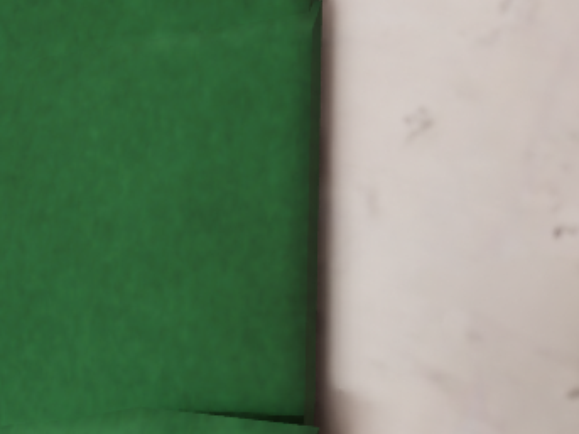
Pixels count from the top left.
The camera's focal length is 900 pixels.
Question: Would you say the spot at (412,83) sits under 3 inches away from the camera?
A: No
B: Yes
Answer: A

Question: Please give distance of the spot at (306,247) from the spot at (211,2).
A: 0.8 inches
B: 2.0 inches
C: 1.2 inches
Answer: B

Question: Depth to the spot at (537,264), please.
A: 5.9 inches
B: 21.4 inches
C: 11.3 inches
Answer: A

Question: Need depth of the spot at (115,271) from the camera.
A: 20.3 inches
B: 11.5 inches
C: 35.9 inches
D: 6.5 inches
Answer: D

Question: Find the distance between the spot at (373,73) and the camera.
A: 3.3 inches
B: 6.4 inches
C: 12.4 inches
D: 23.8 inches
Answer: B

Question: How far does the spot at (301,102) sit from the spot at (115,271)?
A: 0.8 inches
B: 3.9 inches
C: 0.4 inches
D: 1.8 inches
Answer: D

Question: How far from the spot at (373,73) is the spot at (537,264)?
A: 0.8 inches
B: 3.8 inches
C: 1.7 inches
Answer: C

